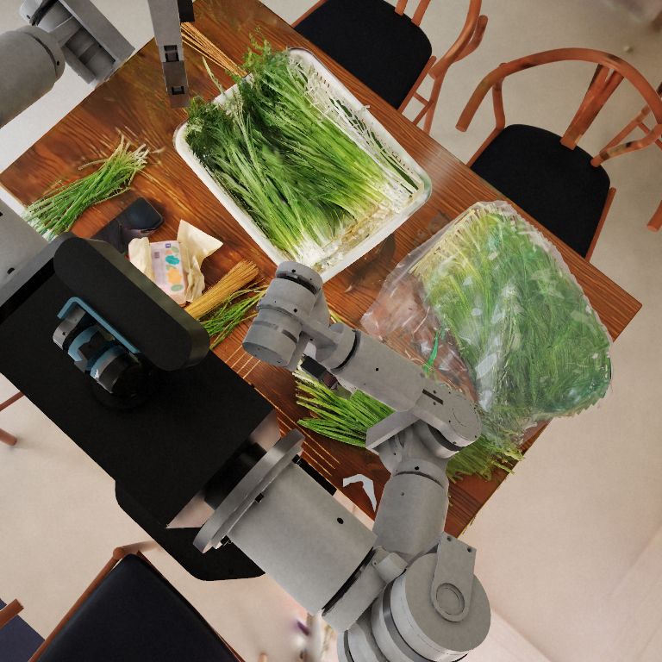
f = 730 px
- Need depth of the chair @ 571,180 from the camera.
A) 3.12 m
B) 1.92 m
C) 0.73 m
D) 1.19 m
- B)
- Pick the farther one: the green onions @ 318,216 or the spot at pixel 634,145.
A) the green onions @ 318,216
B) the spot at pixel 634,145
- B)
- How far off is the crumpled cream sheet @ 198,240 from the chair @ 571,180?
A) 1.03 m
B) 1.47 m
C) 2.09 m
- A)
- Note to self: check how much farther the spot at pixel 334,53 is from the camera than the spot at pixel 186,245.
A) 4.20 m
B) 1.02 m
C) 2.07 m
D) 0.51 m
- D)
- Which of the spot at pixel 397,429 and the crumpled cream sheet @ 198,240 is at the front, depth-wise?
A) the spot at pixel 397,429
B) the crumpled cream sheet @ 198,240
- A)
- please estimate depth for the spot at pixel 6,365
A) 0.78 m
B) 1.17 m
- A)
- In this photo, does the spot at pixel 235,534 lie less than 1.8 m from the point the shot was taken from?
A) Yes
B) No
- A)
